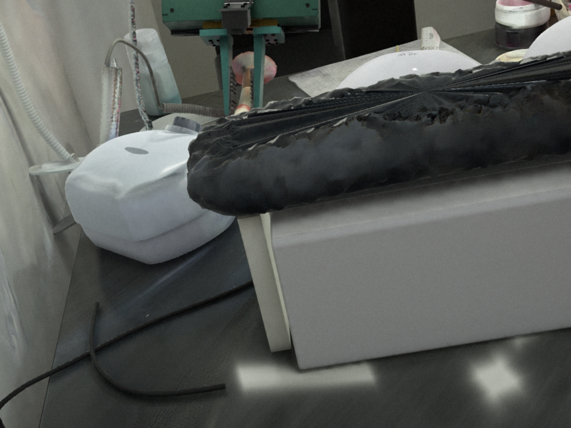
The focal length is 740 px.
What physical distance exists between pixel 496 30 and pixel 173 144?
1.553ft

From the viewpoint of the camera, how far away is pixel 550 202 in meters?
0.414

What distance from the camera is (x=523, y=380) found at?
43.2cm

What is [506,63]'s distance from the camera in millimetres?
477

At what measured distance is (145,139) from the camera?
642 millimetres

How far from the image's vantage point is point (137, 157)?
0.616m

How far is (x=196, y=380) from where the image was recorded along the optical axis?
48.4cm

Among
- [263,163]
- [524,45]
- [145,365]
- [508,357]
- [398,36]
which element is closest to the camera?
[263,163]

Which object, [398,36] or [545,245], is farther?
[398,36]

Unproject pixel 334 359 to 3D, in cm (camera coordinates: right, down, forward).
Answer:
(3.1, 9.2, 46.5)

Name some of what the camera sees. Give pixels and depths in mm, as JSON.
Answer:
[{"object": "grey coiled cable", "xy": [211, 113], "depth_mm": 827}, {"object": "white nail drill machine", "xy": [124, 219], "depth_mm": 581}]

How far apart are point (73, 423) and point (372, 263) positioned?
218 millimetres

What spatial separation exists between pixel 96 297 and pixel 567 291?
13.92 inches

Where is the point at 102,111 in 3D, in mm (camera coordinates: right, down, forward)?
(-171, -96, 688)

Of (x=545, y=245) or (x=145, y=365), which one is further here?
(x=145, y=365)

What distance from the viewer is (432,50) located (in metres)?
0.684

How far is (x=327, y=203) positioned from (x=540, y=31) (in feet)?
1.792

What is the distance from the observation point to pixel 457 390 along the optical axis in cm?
43.4
